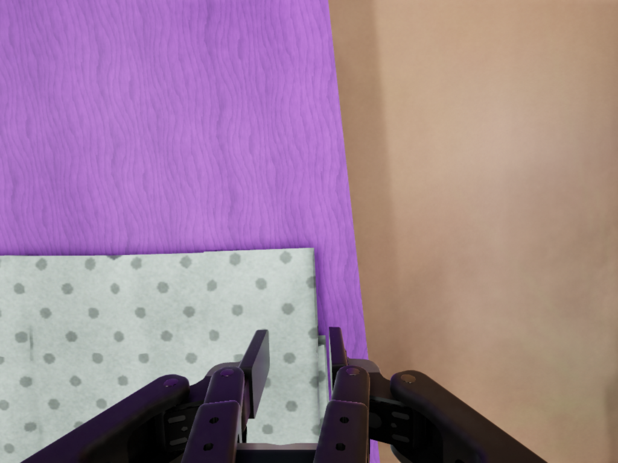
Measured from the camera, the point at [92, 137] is 0.219 metres away.
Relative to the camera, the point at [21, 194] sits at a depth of 0.225 metres.
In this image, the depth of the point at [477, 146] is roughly 0.282 metres.
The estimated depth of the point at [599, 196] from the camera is 0.282 metres.
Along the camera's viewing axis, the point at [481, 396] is 0.305 metres out.
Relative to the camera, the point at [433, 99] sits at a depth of 0.279 metres.
